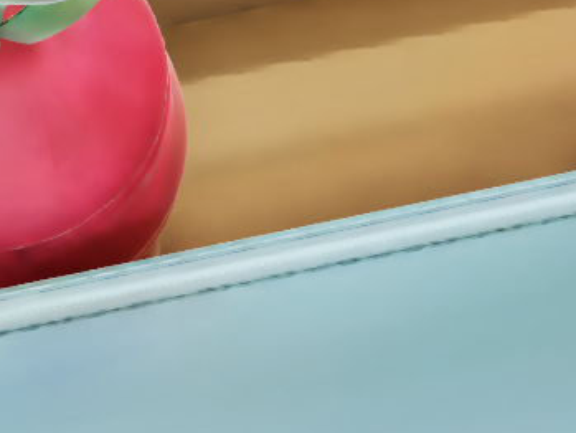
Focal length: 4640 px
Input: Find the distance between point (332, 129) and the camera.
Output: 65.4 centimetres.
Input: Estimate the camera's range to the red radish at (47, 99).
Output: 58.5 centimetres.
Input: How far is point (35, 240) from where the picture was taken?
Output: 59.1 centimetres.
